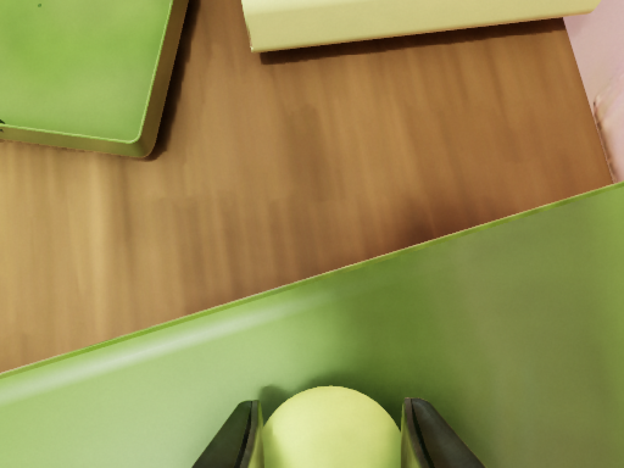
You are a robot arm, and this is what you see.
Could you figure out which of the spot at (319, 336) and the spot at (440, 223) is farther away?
spot at (440, 223)
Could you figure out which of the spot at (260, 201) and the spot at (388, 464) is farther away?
spot at (260, 201)
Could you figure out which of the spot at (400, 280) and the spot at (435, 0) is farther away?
spot at (435, 0)
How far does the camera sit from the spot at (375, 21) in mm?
313
